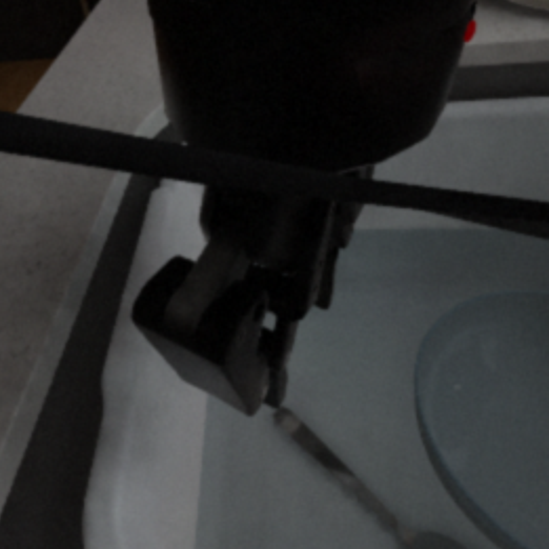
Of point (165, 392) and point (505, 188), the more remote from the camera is point (505, 188).
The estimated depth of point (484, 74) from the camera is 0.363 m.
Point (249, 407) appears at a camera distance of 0.147 m.
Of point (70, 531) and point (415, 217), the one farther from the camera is point (415, 217).
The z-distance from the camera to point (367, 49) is 0.088 m.
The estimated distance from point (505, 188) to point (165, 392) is 0.294 m.
